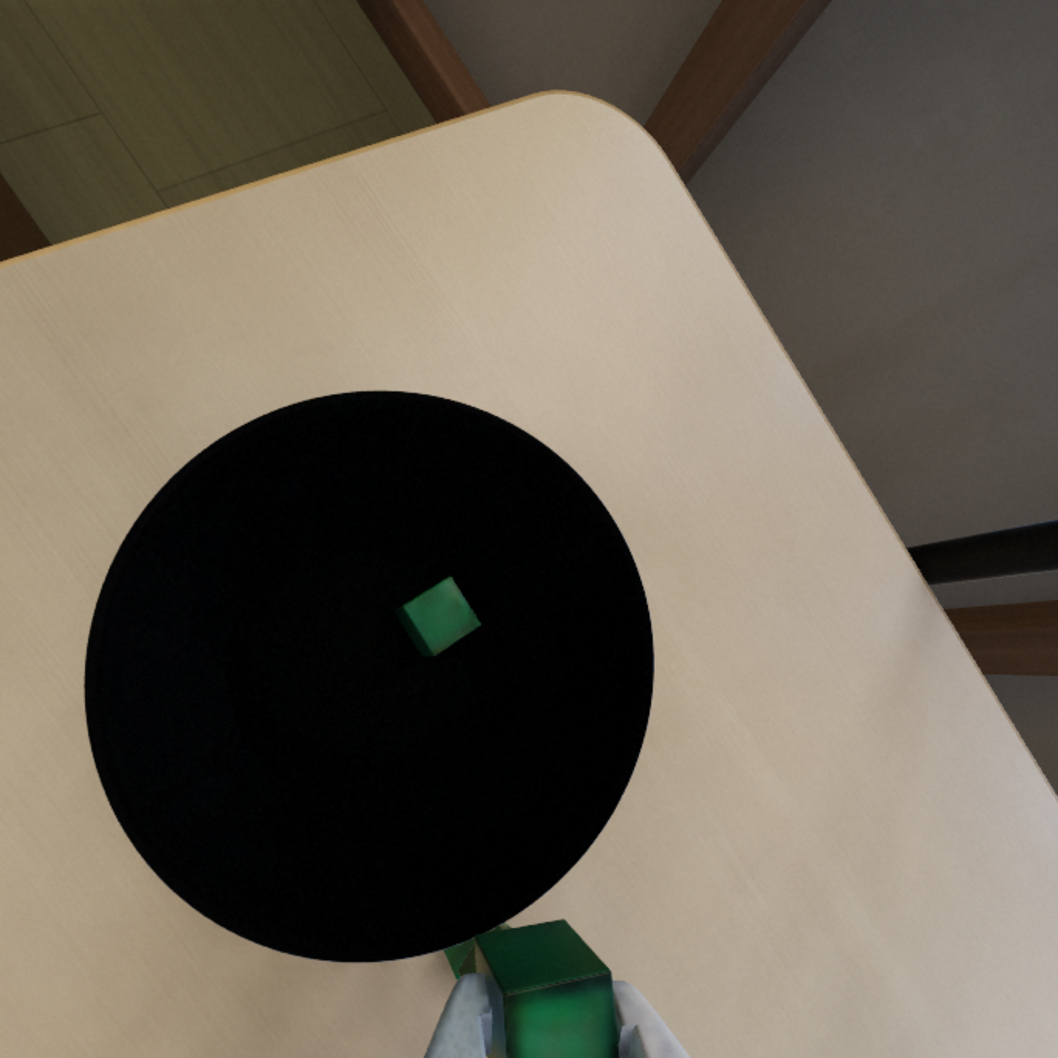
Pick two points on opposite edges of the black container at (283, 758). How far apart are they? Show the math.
Real size ~ 13.0 cm
Opposite edges: (163, 881), (574, 470)
Apparent size = sqrt((574 - 163)**2 + (881 - 470)**2) = 581 px
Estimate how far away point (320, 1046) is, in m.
0.177
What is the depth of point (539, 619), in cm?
17.5
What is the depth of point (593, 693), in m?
0.149
